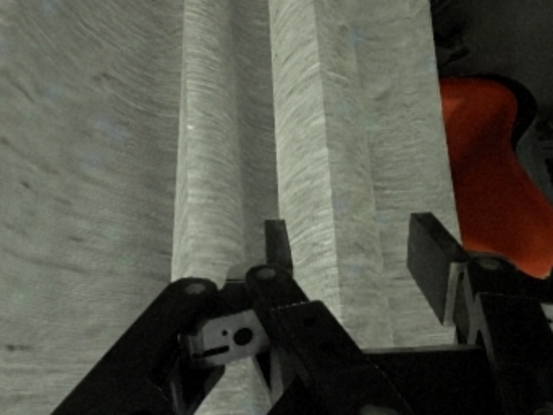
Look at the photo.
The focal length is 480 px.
Does the surface at (500, 365) lie farther from the camera than the surface at (398, 326)?

No.

Find the depth of the surface at (287, 58). (Unit: cm) Digits only.

27.8

Of the surface at (495, 150) and the surface at (21, 121), which is a longer way from the camera?

surface at (495, 150)

depth from camera for the surface at (37, 157)
(Unit: cm) Digits only.

29.7

The surface at (52, 212): less than 40 centimeters from camera?

Yes.

Tell me the distance between the surface at (500, 365) and the surface at (52, 212). (Unit: cm) Digits only.

28.2

